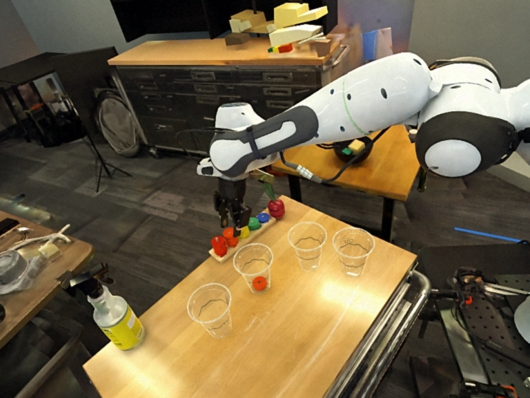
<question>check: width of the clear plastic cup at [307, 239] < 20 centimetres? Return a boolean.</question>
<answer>true</answer>
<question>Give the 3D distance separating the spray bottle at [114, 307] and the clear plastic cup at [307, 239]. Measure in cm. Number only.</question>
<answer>47.0</answer>
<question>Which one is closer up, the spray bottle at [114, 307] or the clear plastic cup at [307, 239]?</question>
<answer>spray bottle</answer>
